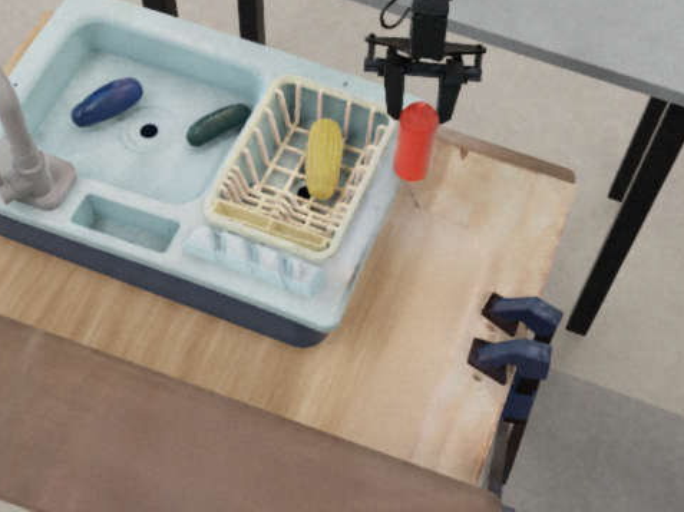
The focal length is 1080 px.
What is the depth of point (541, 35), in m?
1.238
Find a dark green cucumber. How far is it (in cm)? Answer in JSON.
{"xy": [231, 115], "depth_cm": 106.9}
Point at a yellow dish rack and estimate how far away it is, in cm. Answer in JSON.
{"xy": [245, 224], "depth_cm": 96.1}
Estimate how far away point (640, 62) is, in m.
1.223
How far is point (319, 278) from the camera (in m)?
0.932
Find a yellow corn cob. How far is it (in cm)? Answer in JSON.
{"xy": [319, 185], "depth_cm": 101.6}
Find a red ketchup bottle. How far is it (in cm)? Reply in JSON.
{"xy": [407, 148], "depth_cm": 94.4}
